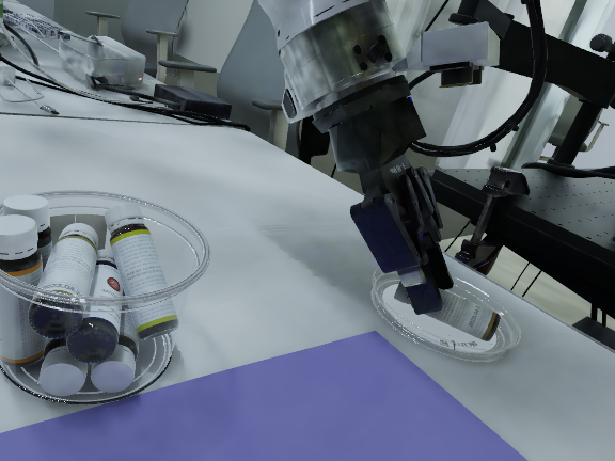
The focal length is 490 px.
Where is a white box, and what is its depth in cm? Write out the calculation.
Pixel: (108, 53)
Opposite edges: (62, 57), (143, 70)
Size in pixels = √((143 − 62)² + (70 − 57)²) = 82 px
Physical size ≈ 15.4 cm
Distance = focal length × physical size / size in pixels = 490 × 15.4 / 82 = 92.0 cm
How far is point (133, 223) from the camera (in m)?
0.282
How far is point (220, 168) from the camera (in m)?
0.632
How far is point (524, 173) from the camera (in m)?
0.760
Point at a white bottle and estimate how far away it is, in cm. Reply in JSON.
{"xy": [457, 318], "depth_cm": 37.8}
